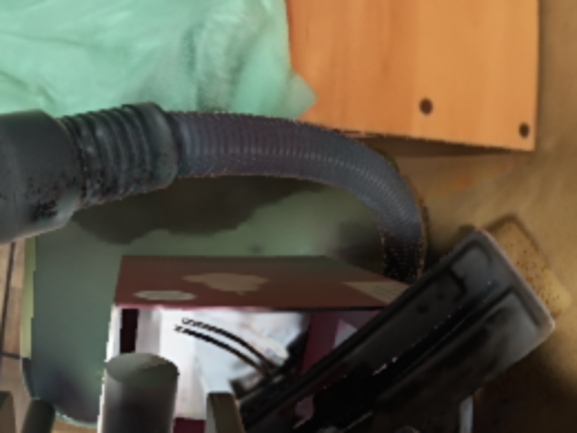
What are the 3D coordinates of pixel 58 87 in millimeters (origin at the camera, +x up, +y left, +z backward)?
(75, 133, -314)

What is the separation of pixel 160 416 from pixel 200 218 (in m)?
0.339

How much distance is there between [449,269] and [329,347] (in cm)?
26.9

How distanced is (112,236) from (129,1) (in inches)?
11.07

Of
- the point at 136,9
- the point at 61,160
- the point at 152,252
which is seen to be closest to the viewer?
the point at 61,160

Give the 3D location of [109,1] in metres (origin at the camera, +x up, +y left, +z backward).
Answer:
(0.125, 0.101, -0.309)

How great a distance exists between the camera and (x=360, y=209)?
58.9 cm

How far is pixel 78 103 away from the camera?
31.7 cm

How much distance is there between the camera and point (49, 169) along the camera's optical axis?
0.685ft

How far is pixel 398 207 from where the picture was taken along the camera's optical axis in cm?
40.8

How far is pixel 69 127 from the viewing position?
22.6cm

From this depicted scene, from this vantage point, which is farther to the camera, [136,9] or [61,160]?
[136,9]

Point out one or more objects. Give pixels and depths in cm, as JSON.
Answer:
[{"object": "vacuum hose", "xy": [52, 158], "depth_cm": 21.0}]

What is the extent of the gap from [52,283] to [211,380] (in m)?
0.249

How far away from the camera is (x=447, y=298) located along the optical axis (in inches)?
11.11

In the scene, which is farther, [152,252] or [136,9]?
[152,252]

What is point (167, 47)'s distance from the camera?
30.9 centimetres

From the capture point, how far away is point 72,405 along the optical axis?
1.795 ft
